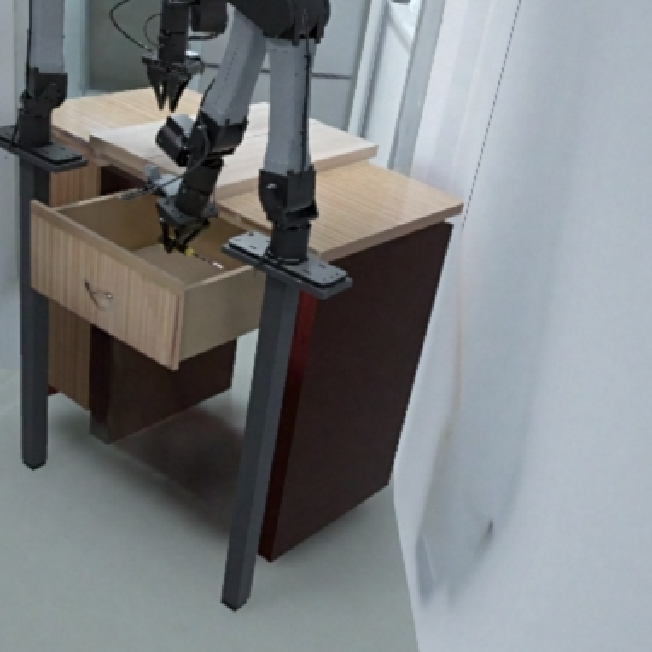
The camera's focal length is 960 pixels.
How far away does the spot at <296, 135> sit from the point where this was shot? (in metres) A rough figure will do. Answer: 1.5 meters
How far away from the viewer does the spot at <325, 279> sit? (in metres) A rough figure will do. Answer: 1.5 meters
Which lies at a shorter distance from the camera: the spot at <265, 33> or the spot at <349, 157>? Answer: the spot at <265, 33>
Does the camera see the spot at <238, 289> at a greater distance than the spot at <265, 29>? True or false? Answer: true
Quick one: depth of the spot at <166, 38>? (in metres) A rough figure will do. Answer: 1.9 meters
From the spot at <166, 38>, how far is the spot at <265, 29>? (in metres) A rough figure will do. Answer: 0.5 meters
